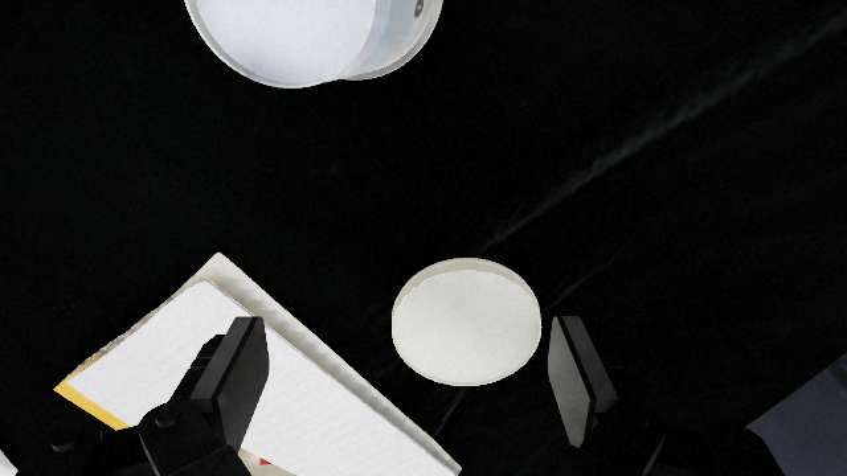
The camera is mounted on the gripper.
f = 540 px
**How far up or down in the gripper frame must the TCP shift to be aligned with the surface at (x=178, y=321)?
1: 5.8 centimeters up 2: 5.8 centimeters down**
2

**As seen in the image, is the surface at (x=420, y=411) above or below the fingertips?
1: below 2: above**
1

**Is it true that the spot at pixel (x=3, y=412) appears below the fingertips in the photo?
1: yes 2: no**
1

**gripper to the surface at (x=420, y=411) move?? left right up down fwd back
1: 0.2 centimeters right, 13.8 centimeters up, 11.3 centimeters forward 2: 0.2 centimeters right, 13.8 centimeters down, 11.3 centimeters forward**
2

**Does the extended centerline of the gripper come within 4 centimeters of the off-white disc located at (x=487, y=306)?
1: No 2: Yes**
1

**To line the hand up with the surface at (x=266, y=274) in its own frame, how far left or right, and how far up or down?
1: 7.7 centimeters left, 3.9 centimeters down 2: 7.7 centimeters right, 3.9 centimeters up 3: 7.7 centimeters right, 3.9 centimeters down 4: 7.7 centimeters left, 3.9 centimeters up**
1

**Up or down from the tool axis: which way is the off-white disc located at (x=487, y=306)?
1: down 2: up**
1

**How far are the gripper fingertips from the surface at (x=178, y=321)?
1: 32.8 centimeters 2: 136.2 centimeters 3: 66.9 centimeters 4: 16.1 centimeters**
4

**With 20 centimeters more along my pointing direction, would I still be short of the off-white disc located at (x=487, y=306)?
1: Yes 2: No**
2

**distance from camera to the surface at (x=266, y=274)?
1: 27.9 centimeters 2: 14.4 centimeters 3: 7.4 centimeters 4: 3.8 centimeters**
1

